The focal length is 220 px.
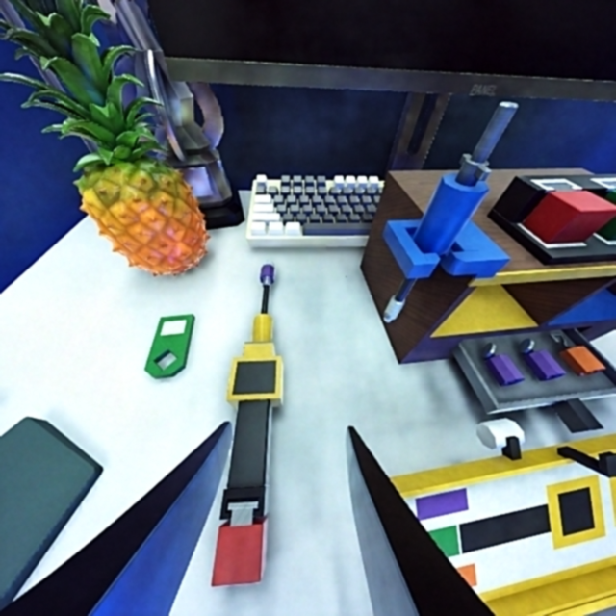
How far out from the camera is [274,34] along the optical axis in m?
0.185

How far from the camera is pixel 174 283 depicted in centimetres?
27.6

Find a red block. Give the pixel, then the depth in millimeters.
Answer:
(238, 551), 121 millimeters

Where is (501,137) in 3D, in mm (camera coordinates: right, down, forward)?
(337, -297, 378)

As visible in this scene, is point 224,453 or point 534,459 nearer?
point 224,453

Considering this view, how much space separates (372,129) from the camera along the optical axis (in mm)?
366

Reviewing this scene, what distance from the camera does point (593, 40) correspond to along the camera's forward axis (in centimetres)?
20.0

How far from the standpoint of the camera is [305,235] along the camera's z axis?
0.305m

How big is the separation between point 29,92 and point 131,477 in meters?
0.490

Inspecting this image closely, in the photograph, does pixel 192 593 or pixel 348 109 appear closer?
pixel 192 593

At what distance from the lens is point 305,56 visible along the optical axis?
19.6 cm

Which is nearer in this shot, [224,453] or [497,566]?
[224,453]

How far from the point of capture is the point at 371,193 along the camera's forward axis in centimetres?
33.8

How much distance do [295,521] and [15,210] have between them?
1.520 feet

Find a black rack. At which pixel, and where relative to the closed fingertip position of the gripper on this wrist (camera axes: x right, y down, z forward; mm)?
(527, 186), offset (145, -132, 43)

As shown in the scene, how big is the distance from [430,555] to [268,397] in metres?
0.136

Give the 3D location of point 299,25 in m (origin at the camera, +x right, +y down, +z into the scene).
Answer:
(-0.007, -0.236, 0.182)

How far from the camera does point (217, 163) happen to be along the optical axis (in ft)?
1.008

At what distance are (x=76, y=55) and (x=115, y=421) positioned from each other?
26.6 centimetres
